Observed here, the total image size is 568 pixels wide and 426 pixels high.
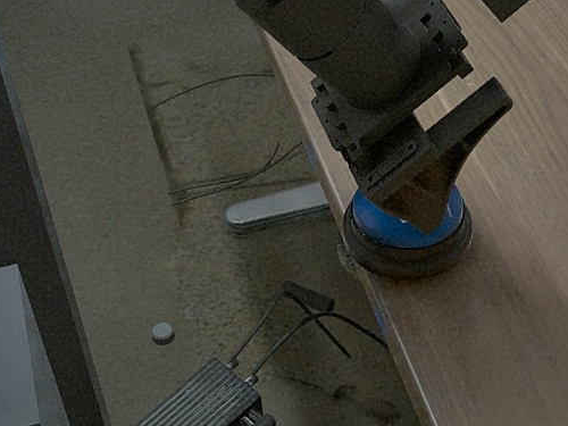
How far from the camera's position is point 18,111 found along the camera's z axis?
124.4cm

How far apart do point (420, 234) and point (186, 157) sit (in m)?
1.49

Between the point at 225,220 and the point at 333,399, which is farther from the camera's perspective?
the point at 225,220

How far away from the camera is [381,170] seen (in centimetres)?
66.7

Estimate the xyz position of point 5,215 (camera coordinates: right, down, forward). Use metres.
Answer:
(-0.301, 0.002, 1.229)

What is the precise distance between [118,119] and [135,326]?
553 mm

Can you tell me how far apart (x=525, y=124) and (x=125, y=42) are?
1.73 meters

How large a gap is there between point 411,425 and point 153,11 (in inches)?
48.79

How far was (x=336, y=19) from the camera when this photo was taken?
61.6 cm

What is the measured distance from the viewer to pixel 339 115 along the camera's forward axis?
69.5cm

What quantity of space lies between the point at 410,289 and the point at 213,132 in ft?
5.02

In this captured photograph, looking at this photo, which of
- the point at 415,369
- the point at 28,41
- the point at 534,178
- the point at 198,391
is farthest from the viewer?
the point at 28,41

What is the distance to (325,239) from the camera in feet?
6.62

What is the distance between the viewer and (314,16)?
609mm

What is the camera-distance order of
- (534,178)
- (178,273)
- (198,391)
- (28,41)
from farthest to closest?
(28,41) → (178,273) → (198,391) → (534,178)

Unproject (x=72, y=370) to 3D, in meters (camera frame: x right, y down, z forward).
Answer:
(-0.266, 0.198, 1.426)

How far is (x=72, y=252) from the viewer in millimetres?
2033

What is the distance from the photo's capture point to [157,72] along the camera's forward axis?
2.40m

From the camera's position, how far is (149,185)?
2.15m

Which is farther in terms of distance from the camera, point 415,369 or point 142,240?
point 142,240

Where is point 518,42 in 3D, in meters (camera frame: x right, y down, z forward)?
(0.192, -0.140, 0.935)

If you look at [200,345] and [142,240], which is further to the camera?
[142,240]

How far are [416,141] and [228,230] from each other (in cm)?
140.0
